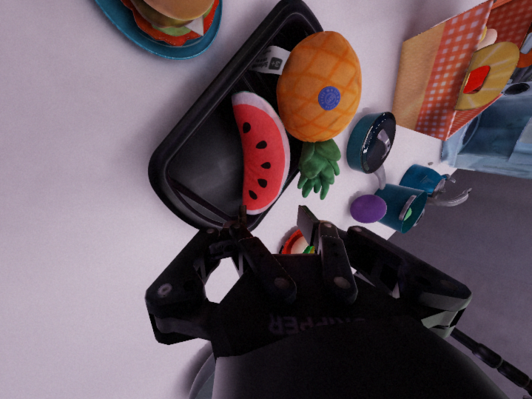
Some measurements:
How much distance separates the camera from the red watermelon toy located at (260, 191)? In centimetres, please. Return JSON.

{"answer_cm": 19.5}

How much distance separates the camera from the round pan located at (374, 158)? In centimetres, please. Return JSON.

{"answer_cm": 32.0}

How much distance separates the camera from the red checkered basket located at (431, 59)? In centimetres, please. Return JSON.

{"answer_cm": 27.4}

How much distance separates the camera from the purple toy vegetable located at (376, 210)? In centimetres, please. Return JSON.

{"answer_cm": 36.9}

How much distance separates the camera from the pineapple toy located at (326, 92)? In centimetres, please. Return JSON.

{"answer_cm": 15.1}

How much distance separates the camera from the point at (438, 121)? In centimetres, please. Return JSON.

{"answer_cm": 29.7}

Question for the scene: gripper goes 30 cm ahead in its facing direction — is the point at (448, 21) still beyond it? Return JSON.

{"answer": false}

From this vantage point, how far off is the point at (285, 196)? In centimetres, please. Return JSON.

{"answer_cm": 28.6}

